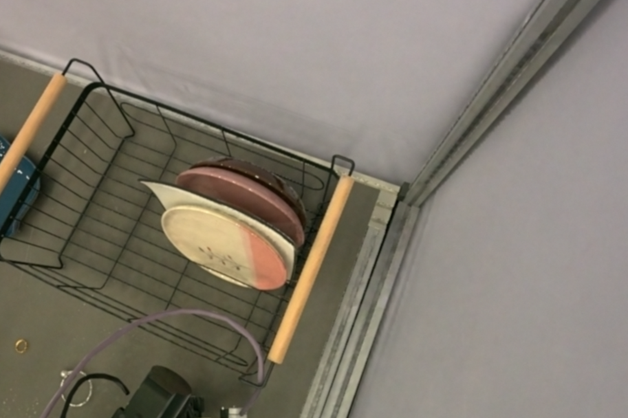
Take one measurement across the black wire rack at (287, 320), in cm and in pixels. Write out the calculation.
Real size ≈ 46.3 cm
Edges: (5, 154), (315, 278)
Apparent size = √((315 - 5)² + (278 - 154)²) = 334 px
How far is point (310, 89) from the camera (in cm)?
62.0
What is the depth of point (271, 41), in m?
0.551
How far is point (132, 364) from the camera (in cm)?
71.6
